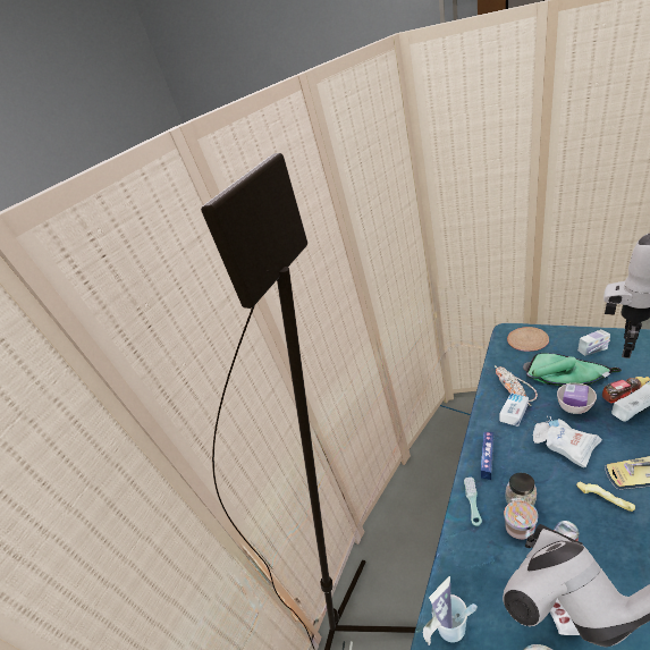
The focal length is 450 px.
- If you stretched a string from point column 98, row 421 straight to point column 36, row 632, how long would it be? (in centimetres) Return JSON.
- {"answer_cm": 39.2}
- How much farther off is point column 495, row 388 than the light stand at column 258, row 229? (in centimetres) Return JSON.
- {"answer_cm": 82.5}
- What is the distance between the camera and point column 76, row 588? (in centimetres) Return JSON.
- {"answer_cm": 85.3}
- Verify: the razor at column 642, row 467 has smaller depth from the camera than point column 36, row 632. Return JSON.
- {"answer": false}
